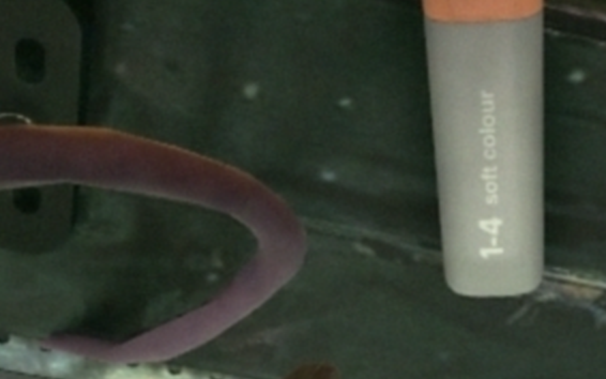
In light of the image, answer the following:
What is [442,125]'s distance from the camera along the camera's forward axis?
0.199 m

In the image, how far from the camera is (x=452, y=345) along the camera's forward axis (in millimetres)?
248

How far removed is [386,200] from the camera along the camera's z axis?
0.747 ft

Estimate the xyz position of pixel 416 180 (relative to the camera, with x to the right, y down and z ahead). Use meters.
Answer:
(0.026, -0.002, 0.223)

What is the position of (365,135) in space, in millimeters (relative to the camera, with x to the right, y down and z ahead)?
(14, -12, 218)

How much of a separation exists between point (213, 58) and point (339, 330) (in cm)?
7.9

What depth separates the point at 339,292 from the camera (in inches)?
9.54

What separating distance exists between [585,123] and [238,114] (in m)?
0.076

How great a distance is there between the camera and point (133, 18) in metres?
0.208

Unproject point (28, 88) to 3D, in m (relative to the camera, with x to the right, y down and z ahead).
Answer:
(-0.056, -0.021, 0.211)

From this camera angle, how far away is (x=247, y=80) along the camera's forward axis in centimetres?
21.3

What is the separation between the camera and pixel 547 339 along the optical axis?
0.243m

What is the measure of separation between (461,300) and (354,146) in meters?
0.050

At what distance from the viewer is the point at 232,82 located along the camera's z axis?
0.702ft

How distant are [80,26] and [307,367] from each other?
3.69 inches

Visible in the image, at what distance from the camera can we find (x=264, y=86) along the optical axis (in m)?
0.214
